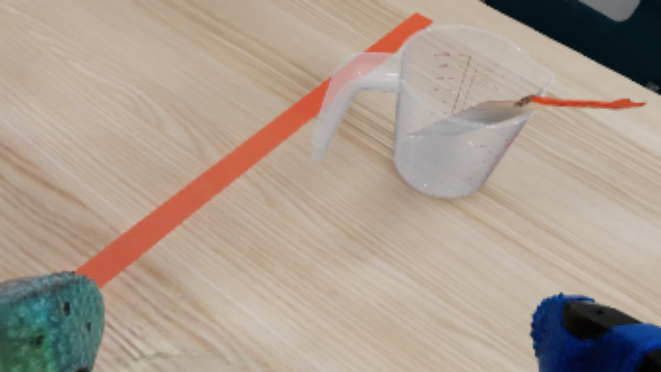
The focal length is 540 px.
The forward offset of the clear empty measuring cup at pixel (446, 157) from the gripper's fingertips along the gripper's axis is 22 cm.
The forward offset of the metal sheet at pixel (501, 111) from the gripper's fingertips along the gripper's axis is 20 cm.
The distance separating the surface at (8, 74) from the fingertips is 40 cm.
